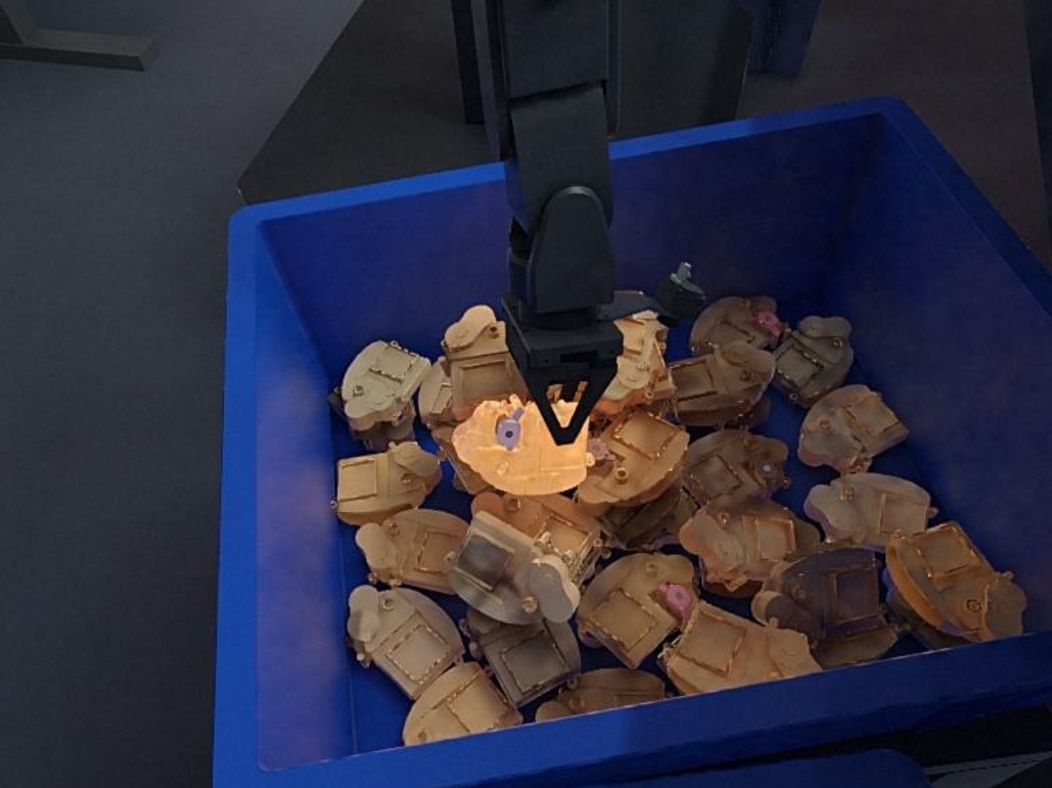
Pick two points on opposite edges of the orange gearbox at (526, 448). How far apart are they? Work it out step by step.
True span ≈ 10.5 cm
Edges: (458, 426), (586, 467)
Span in the image = √((586 - 458)² + (467 - 426)²) = 134 px
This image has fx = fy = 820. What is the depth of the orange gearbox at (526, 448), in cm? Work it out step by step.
Distance from the camera = focal length × true span / span in the image = 820 × 10.5 / 134 = 64.3 cm
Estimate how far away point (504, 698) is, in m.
0.663
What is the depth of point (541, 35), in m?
0.448
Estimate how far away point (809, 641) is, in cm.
62.7
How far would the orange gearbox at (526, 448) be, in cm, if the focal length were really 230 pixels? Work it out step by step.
Distance from the camera = focal length × true span / span in the image = 230 × 10.5 / 134 = 18.0 cm
